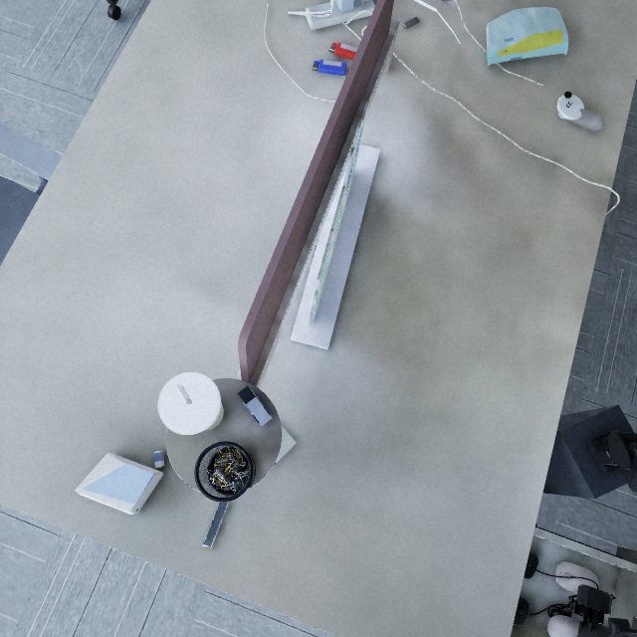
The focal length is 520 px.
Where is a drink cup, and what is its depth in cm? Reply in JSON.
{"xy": [183, 418], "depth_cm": 74.4}
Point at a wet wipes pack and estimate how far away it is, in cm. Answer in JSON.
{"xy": [541, 37], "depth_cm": 123.3}
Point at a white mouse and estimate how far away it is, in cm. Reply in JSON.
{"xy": [564, 568], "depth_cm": 117.3}
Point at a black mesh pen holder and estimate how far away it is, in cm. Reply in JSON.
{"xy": [225, 464], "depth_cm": 84.4}
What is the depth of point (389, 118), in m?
1.235
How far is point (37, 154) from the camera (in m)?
1.312
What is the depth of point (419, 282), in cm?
112.6
